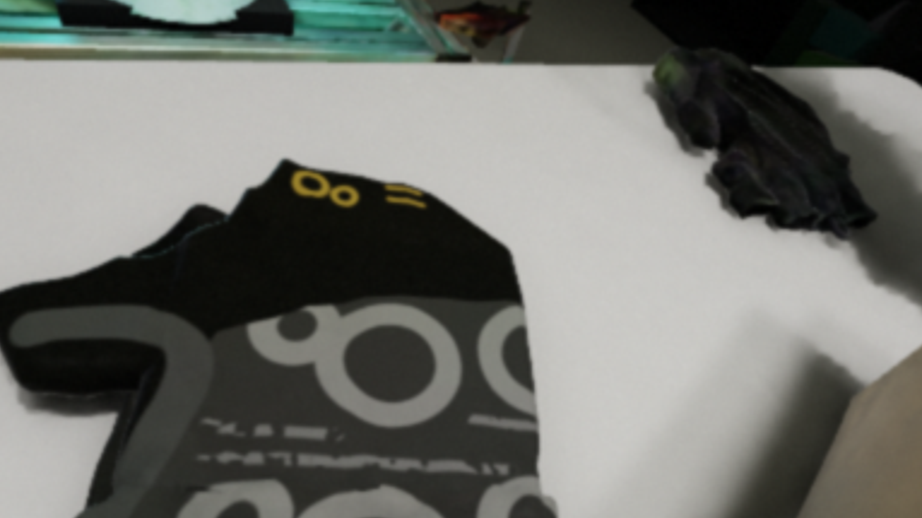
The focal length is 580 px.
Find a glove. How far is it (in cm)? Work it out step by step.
Pixel: (299, 410)
Opposite edges: (117, 458), (529, 356)
Apparent size = √((529 − 117)² + (458 − 356)²) = 424 px
Actual size ≈ 11.3 cm
Depth = focal length × actual size / apparent size = 580 × 11.3 / 424 = 15.5 cm
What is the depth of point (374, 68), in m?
0.330
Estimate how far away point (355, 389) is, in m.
0.162
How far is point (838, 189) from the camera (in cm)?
35.4
